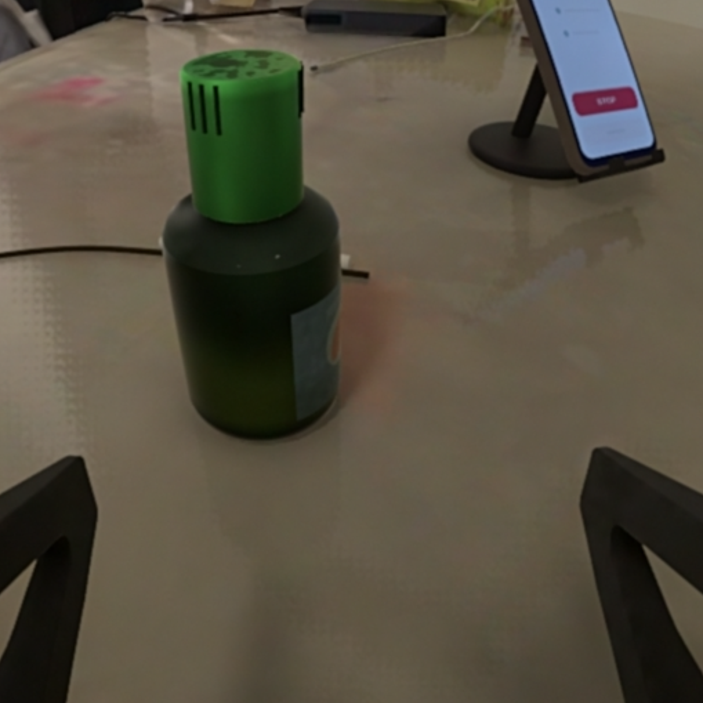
gripper aperture needed for the dark green bottle @ (281, 274)?
Answer: ~2.3 in.
gripper aperture needed for the green cap @ (228, 108)?
Answer: ~1.4 in.
between the phone @ (561, 28) and the dark green bottle @ (281, 274) which is further from camera
Answer: The phone.
